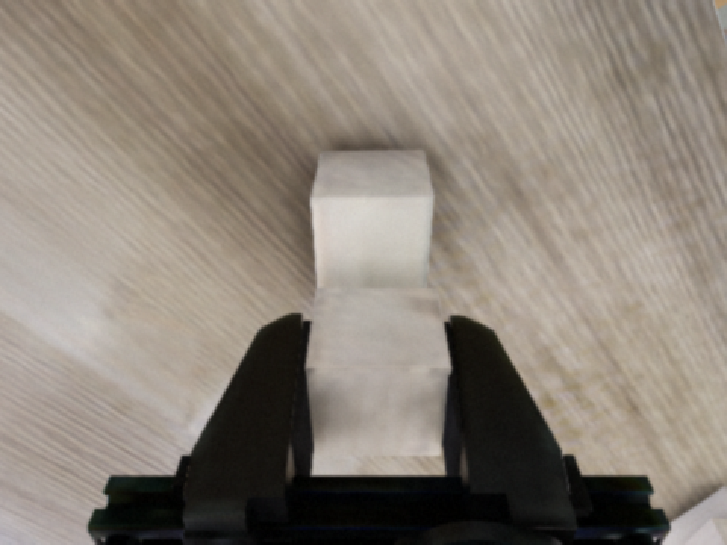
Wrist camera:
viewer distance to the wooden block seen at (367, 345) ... 11.2 cm
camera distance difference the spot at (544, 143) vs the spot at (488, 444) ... 5.5 cm
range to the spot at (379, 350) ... 11.1 cm
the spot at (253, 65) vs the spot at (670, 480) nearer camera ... the spot at (253, 65)
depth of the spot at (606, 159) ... 15.1 cm
